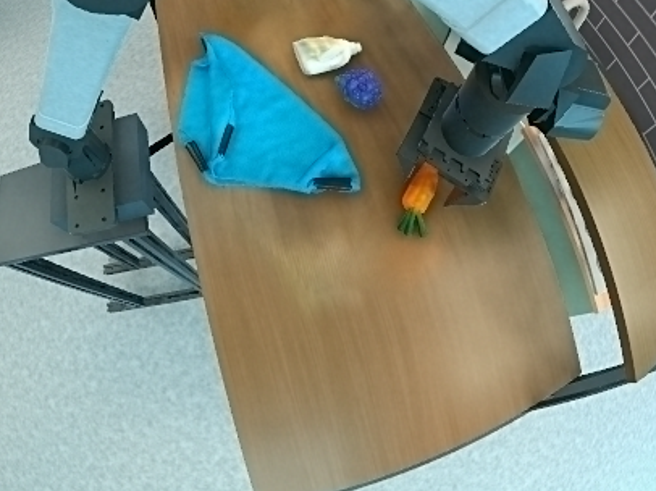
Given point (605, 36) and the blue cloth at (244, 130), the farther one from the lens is point (605, 36).
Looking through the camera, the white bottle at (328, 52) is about four hundred seventy-seven millimetres away.
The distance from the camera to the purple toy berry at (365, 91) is four hundred forty-one millimetres.
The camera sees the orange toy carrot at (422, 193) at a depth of four hundred thirty-three millimetres.
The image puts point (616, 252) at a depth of three hundred thirty-five millimetres.
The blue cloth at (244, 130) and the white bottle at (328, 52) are one hundred seventy millimetres apart.
